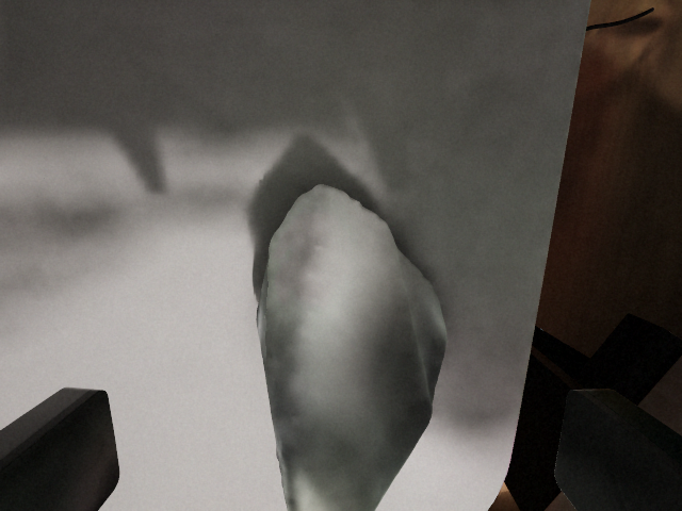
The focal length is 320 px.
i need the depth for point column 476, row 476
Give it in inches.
6 inches
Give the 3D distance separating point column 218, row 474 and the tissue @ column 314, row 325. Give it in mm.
133 millimetres
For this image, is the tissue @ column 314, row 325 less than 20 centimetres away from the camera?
yep
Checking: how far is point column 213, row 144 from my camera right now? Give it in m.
0.13 metres
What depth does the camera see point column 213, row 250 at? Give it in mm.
137 millimetres
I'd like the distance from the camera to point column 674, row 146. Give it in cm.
82 centimetres
